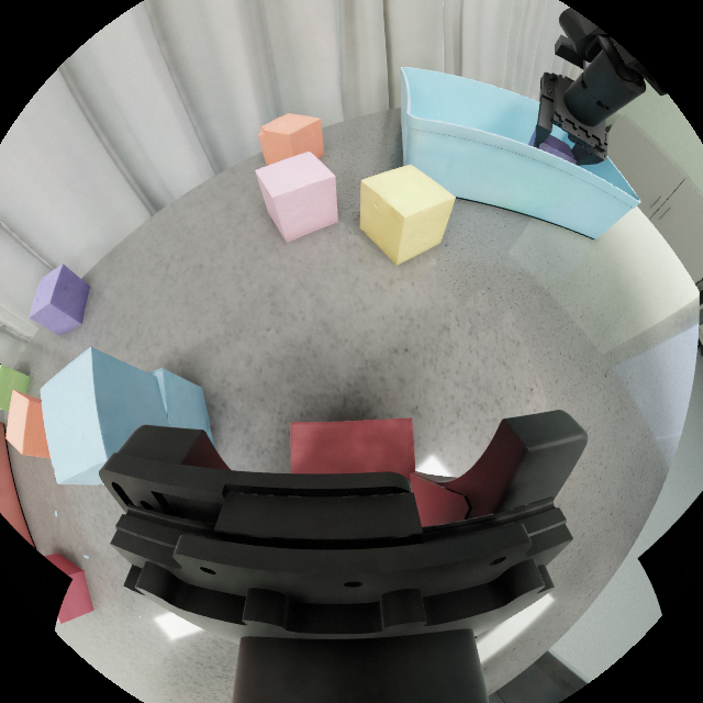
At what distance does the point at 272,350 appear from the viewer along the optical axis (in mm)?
226

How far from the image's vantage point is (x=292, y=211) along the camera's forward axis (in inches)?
9.12

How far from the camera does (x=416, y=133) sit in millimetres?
211

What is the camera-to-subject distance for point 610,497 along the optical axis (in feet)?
0.565

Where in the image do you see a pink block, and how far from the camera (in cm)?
(299, 187), 21.1 cm

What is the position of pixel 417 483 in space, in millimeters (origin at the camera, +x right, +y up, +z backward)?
(29, -57, -111)

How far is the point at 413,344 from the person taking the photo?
0.228 meters

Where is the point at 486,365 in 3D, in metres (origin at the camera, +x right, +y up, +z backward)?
(0.115, -0.012, -0.221)

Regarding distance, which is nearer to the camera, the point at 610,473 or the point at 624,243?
the point at 610,473

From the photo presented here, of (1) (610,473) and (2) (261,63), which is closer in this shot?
(1) (610,473)

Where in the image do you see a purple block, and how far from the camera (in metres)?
(59,310), 0.200 metres

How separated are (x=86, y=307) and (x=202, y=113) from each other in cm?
30.3

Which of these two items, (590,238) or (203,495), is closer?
(203,495)

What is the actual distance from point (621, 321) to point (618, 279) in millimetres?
77

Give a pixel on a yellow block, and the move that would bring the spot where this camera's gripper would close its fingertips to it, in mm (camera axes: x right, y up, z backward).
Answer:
[392, 197], offset (34, 198, -51)

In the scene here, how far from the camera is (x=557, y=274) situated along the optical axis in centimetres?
25.6

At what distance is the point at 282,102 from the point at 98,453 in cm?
48.2

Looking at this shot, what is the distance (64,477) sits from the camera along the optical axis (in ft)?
0.254

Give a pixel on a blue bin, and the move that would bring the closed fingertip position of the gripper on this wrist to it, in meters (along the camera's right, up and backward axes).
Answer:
[483, 147], offset (0.134, 0.278, -0.058)

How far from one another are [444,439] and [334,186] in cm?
23.8

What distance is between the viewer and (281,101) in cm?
30.2
